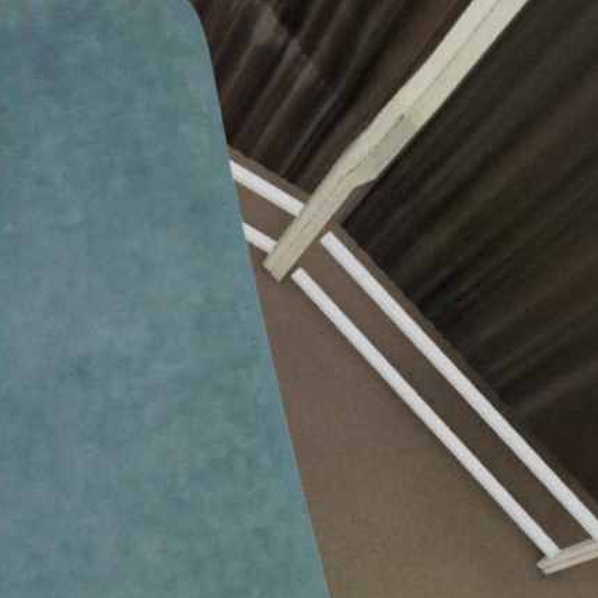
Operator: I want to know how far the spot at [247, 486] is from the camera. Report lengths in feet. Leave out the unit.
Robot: 4.3
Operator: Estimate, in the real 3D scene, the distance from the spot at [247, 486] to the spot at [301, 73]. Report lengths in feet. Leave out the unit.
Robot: 1.8
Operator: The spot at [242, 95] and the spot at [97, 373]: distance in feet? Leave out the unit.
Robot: 1.9
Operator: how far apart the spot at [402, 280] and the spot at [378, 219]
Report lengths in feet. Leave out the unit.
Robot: 0.3
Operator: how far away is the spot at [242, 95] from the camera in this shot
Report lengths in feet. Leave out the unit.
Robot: 5.9
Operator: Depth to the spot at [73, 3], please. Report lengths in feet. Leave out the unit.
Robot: 4.5
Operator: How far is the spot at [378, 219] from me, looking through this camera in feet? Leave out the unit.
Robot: 6.0
